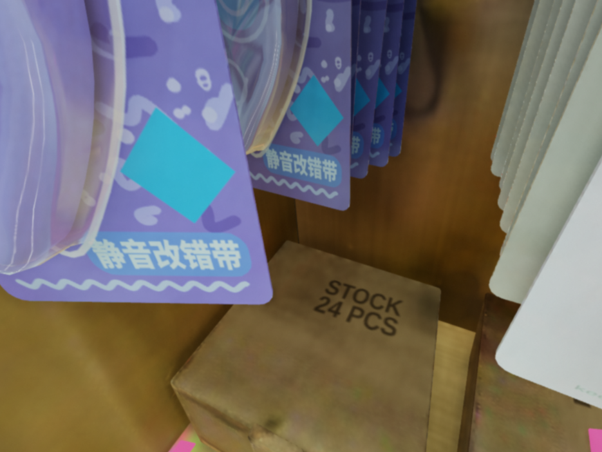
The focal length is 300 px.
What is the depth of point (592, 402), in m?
0.058
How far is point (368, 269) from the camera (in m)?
0.273
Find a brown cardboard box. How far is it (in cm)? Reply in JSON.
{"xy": [305, 396], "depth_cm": 18.0}
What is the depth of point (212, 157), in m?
0.060
